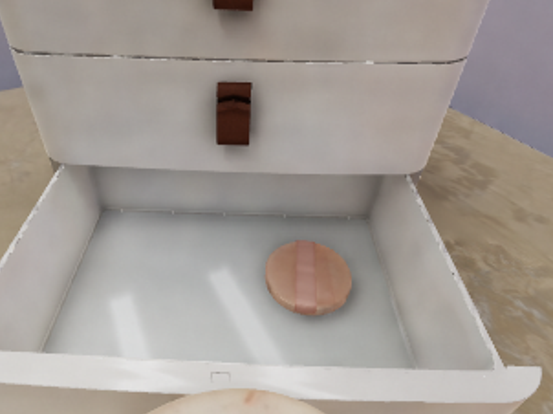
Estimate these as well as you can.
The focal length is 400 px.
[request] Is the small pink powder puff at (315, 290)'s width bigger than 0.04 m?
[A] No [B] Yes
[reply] [B]
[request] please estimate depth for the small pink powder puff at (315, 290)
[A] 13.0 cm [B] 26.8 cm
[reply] [B]
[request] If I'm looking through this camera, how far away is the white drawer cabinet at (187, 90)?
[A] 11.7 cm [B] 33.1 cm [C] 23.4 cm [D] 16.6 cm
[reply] [C]
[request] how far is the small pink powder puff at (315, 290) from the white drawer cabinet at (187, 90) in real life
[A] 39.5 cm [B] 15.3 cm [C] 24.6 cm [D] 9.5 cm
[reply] [B]
